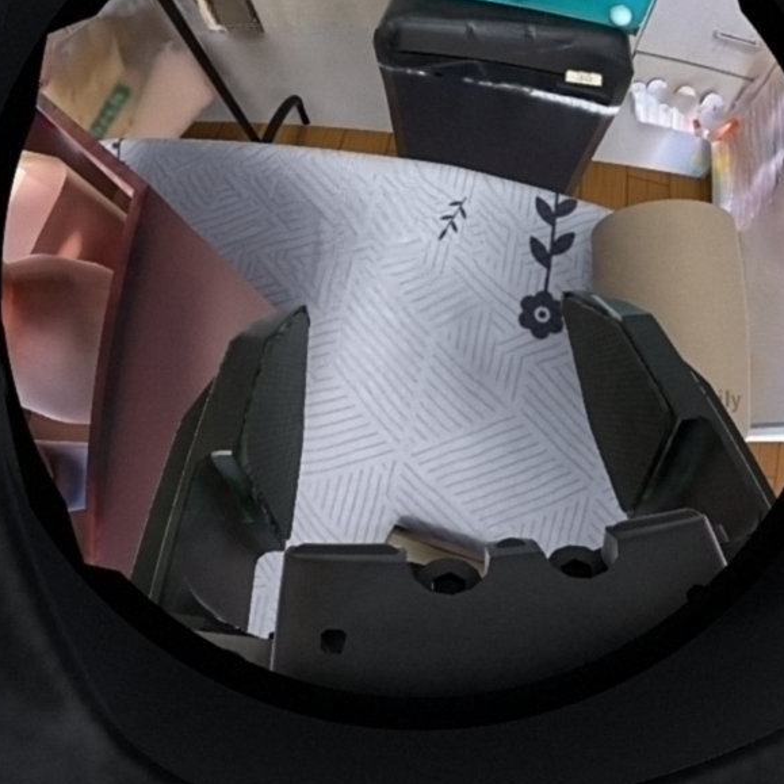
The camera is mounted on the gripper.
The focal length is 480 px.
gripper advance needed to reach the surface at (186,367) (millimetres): 19
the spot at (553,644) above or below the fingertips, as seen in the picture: below
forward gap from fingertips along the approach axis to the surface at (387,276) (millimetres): 133
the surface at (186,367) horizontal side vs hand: left
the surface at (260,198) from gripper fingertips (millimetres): 204
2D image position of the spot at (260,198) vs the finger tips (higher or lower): higher
